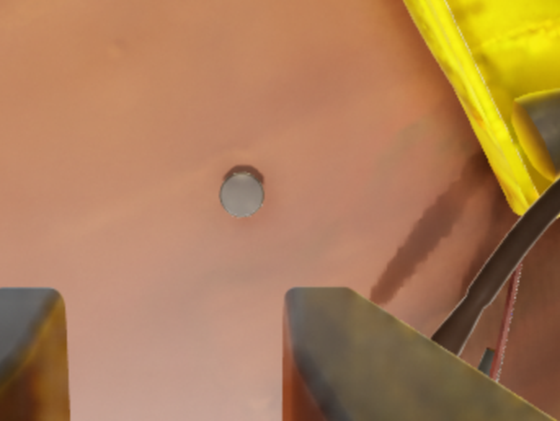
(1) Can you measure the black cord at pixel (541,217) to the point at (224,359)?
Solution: My estimate is 0.055 m.
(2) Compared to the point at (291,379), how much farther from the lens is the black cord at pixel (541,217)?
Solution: My estimate is 0.113 m.
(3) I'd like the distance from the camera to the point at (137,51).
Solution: Its depth is about 0.204 m.
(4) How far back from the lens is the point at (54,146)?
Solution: That's 0.205 m.
